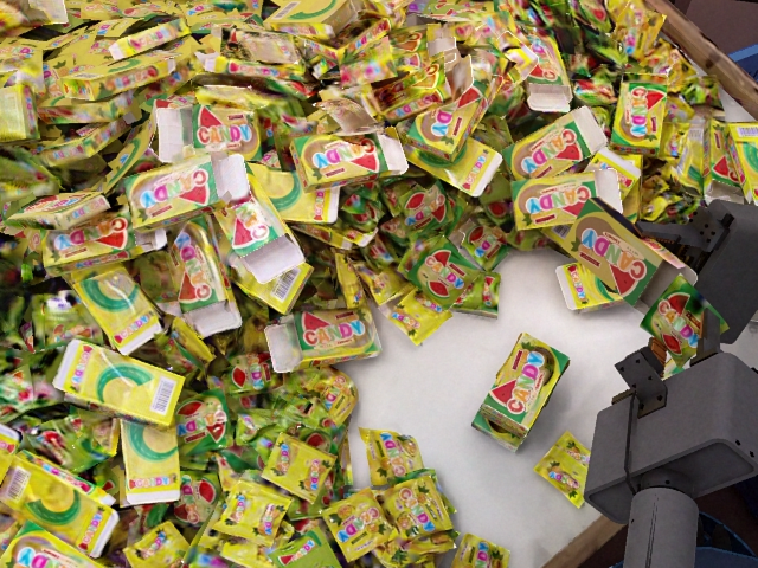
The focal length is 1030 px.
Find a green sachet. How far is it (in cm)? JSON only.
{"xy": [670, 326], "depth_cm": 87.8}
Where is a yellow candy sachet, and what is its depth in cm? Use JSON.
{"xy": [381, 445], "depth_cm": 111.0}
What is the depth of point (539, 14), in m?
1.284
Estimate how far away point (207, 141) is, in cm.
105.6
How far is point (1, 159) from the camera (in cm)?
107.7
